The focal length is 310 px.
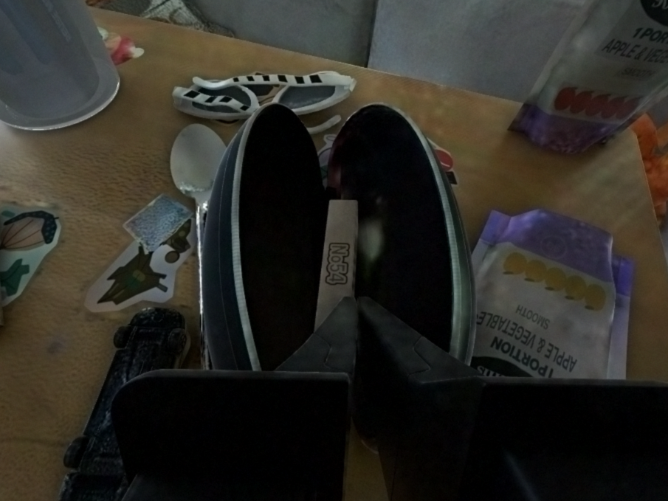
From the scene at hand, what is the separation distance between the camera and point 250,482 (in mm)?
39

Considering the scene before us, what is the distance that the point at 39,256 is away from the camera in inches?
6.50

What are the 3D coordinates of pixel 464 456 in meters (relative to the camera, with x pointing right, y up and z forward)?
(0.017, -0.027, 0.041)

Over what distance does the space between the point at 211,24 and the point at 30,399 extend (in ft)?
4.483

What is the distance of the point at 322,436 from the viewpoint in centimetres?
3.9

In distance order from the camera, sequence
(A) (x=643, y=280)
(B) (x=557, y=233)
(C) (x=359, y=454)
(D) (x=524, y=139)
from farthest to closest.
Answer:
(D) (x=524, y=139) > (A) (x=643, y=280) > (B) (x=557, y=233) > (C) (x=359, y=454)

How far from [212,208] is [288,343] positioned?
0.070 meters

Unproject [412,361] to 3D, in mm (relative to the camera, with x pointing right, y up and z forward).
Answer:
(16, -23, 65)

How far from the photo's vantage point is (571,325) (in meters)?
0.140

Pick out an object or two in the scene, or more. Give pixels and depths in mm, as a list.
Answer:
- wooden block [336,279]: 135 mm
- white sunglasses [328,91]: 220 mm

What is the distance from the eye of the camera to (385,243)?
0.164 meters

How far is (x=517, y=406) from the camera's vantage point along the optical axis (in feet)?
0.124

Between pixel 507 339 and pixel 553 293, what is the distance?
3.1cm

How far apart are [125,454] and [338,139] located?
181 millimetres

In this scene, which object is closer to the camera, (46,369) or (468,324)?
(468,324)

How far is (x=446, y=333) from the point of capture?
0.125 m

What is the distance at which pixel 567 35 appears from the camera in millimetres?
177

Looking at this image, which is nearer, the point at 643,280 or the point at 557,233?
the point at 557,233
